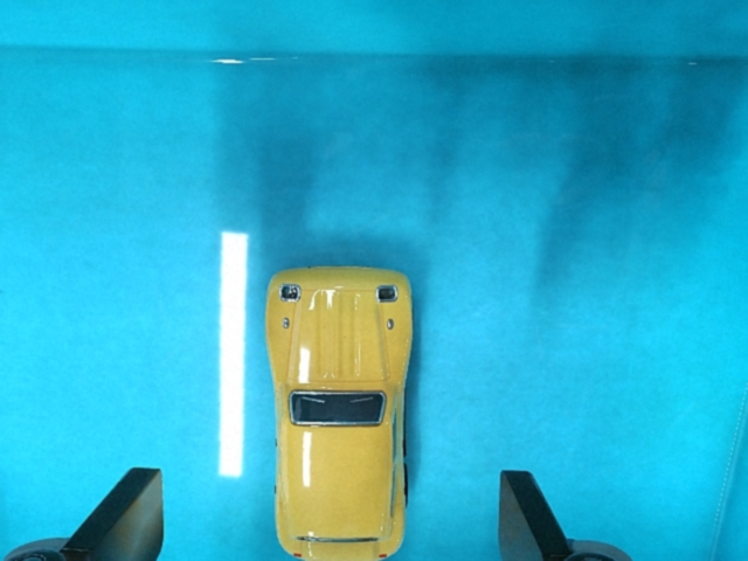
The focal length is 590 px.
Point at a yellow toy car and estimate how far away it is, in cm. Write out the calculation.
Pixel: (329, 336)
Edges: (274, 413), (405, 413)
Apparent span = 405 - 274 = 131 px
Physical span ~ 4.2 cm
Distance = focal length * physical span / apparent span = 590 * 4.2 / 131 = 18.9 cm
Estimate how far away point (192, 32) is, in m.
0.150
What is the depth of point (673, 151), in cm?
19.0
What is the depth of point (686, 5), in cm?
11.9
